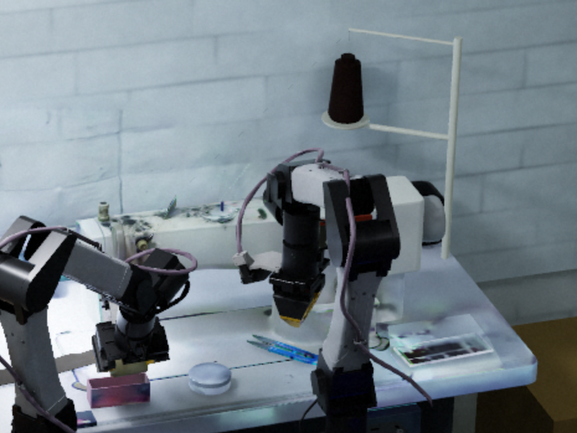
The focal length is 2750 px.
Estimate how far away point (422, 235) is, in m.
4.489
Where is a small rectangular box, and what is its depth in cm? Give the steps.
Pixel: (140, 390)
Opposite edges: (86, 394), (149, 387)
Size in the image = sqrt((149 - 86)^2 + (394 - 387)^2) = 63 px
Physical size: about 9.8 cm
Depth = focal length * physical size / size in the image = 2750 * 9.8 / 63 = 427.8 cm
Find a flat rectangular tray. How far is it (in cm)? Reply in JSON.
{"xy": [451, 350], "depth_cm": 447.6}
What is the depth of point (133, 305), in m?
4.034
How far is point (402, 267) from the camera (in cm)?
449.4
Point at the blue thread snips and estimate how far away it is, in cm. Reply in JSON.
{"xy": [313, 360], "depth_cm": 441.8}
